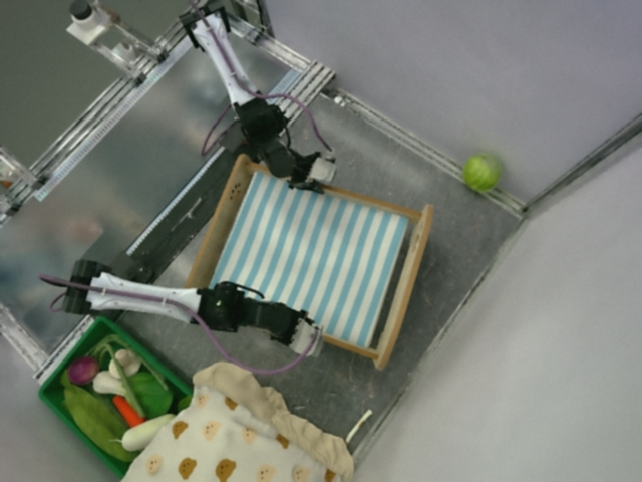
Operator: Measure how far the green cabbage ball @ (482, 168) and the long green leafy vegetable @ (100, 417) are from each other. In m, please. Roughly is fine. Just the number.
Robot: 1.15
Operator: At what distance from the camera does the long green leafy vegetable @ (100, 417) appear in m? Roughly is fine. Just the number.
Robot: 0.89
Operator: How much extra depth does the point at (89, 194) have over the small bear print pillow @ (278, 398) in m? Roughly is fine. Just the number.
Robot: 0.21
Operator: Tell me the distance from the viewpoint to the green cabbage ball @ (482, 168). In m, please. Roughly is fine. Just the number.
Robot: 0.94
Operator: How much farther off is the point at (374, 143) than the purple onion @ (85, 366) in m? Roughly is fine. Just the number.
Robot: 0.17
Operator: How far is the point at (308, 408) from me, looking through this camera in m? Roughly is fine. Just the number.
Robot: 0.91
Operator: The point at (92, 240) — depth in m? Roughly is fine. Just the number.
Robot: 1.08
Operator: From the camera, how far is the point at (156, 57) in m? Roughly is fine. Just the number.
Robot: 1.24
